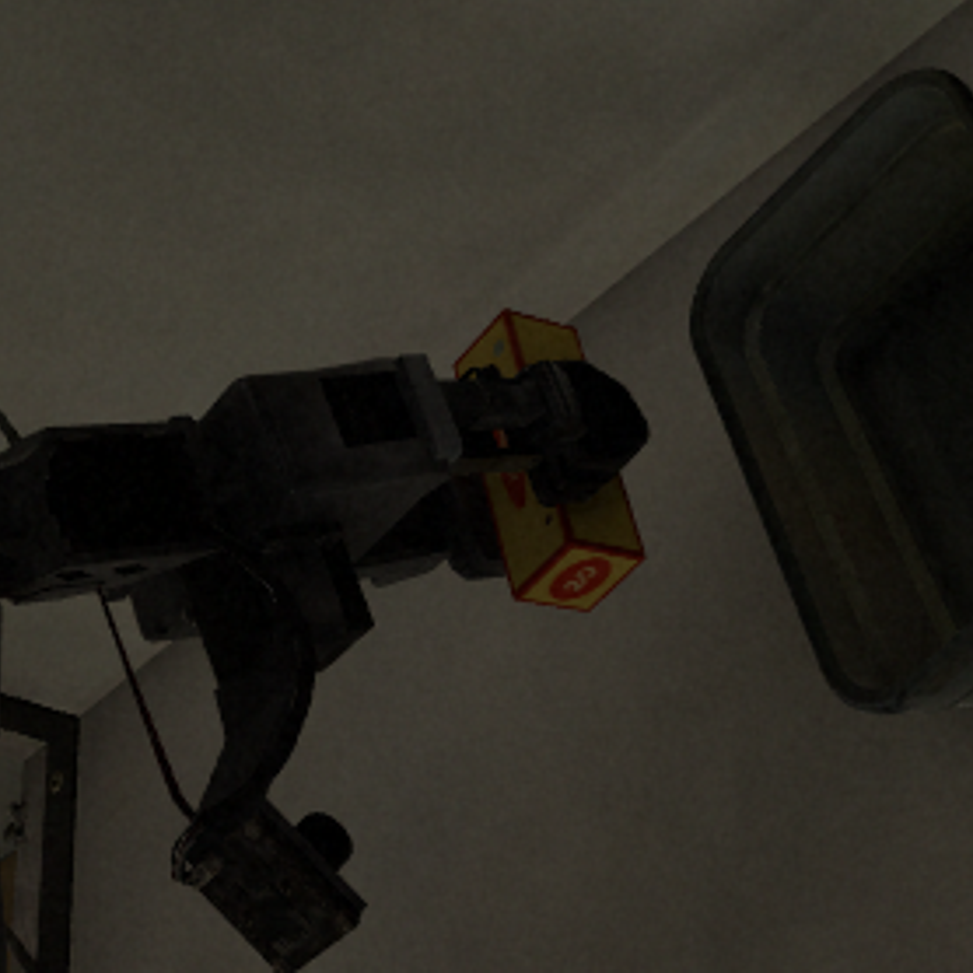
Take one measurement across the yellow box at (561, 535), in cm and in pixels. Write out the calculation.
Physical span ≈ 3.7 cm
Edges: (500, 551), (632, 518)
Apparent span = √((632 - 500)² + (551 - 518)²) = 136 px
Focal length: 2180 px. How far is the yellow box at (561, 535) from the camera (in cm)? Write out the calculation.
Distance = focal length · physical span / apparent span = 2180 · 3.7 / 136 = 59.3 cm
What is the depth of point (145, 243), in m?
0.718
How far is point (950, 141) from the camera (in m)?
0.625
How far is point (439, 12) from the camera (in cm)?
66.9
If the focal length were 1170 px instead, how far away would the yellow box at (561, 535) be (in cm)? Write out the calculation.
Distance = focal length · physical span / apparent span = 1170 · 3.7 / 136 = 31.8 cm
